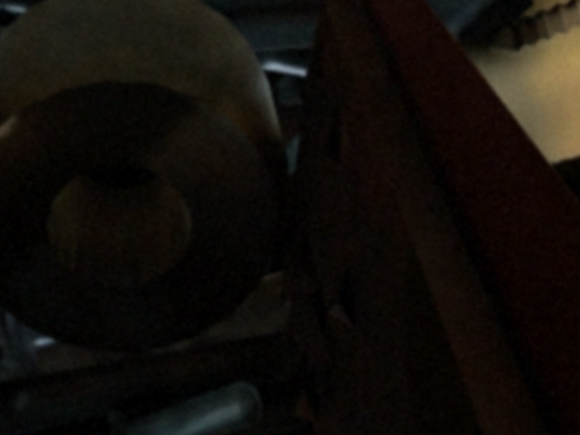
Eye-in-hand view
<question>How far does the surface at column 494, row 180 lie from the point of view of this shot? Report lengths in m. No need to be exact. Answer in JSON.</question>
<answer>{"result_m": 0.05}</answer>
<question>Hey, which is nearer the camera, the surface at column 272, row 317 or the hollow cylinder seen at column 164, row 154? Answer in JSON.</question>
<answer>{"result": "hollow cylinder seen at column 164, row 154"}</answer>
<question>How far into the scene is the surface at column 266, row 172, counting from the camera? Report lengths in m. No need to be exact. Answer in JSON.</question>
<answer>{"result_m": 0.07}</answer>
<question>Please estimate how far the surface at column 117, row 288 lies from the surface at column 373, row 45. Report lengths in m. No need to be exact. Answer in JSON.</question>
<answer>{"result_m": 0.02}</answer>
<question>Tell me how far into the scene the surface at column 218, row 401 sits, measured from the camera. Report lengths in m. No need to be exact. Answer in JSON.</question>
<answer>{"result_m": 0.12}</answer>
<question>Distance from the hollow cylinder seen at column 164, row 154 to the surface at column 1, row 129? Report lengths in m. No need to be exact. Answer in JSON.</question>
<answer>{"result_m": 0.01}</answer>
<question>Range to the surface at column 1, row 129? Report lengths in m. No need to be exact. Answer in JSON.</question>
<answer>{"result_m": 0.06}</answer>
<question>From the camera, how far is the surface at column 373, row 45? Report lengths in m. No need to be exact. Answer in JSON.</question>
<answer>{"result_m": 0.06}</answer>
